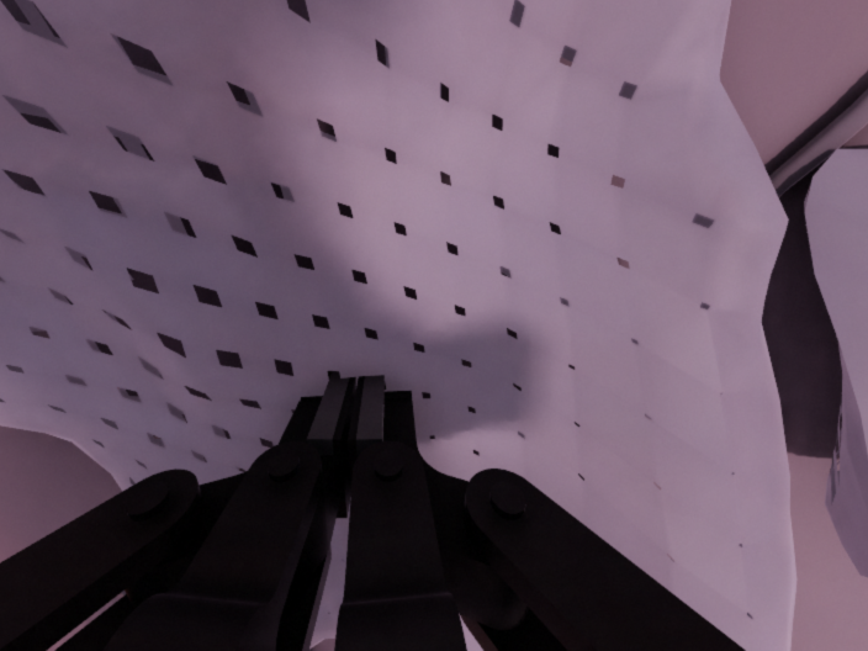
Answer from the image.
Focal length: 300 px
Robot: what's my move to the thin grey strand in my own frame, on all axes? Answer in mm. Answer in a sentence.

The move that takes the tool tip to the thin grey strand, in its own frame, is 125 mm right, 65 mm up and 17 mm forward.

